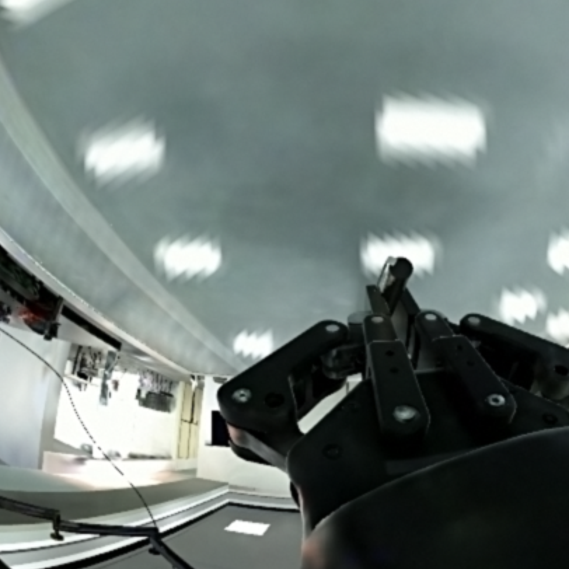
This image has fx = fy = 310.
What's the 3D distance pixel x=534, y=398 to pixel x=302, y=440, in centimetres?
about 6.9 cm

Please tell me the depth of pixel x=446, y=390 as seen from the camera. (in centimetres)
about 8.2 cm

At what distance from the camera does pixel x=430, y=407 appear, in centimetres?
about 7.7 cm

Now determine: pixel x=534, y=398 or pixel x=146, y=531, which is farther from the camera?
pixel x=146, y=531

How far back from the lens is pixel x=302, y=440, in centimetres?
about 7.3 cm

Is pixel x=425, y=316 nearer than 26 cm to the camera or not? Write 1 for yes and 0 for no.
1

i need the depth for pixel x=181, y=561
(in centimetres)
about 52.2 cm

